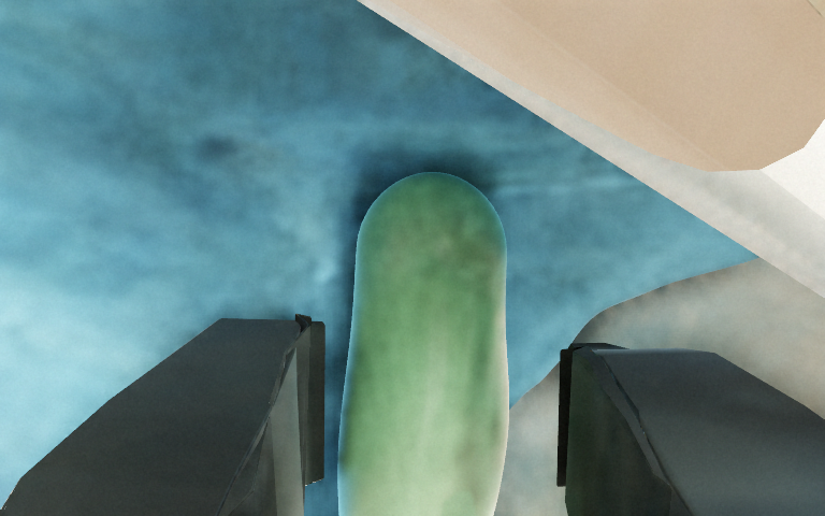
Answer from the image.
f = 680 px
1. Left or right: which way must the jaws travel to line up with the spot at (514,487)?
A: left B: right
B
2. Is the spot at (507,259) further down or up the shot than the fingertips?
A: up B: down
A
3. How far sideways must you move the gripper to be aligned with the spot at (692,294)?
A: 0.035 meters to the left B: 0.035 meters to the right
B
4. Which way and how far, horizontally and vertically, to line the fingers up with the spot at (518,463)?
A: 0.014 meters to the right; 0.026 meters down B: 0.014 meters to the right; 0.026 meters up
A
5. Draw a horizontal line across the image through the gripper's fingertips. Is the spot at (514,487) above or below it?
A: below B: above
A
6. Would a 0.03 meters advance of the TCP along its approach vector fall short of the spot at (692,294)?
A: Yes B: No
B
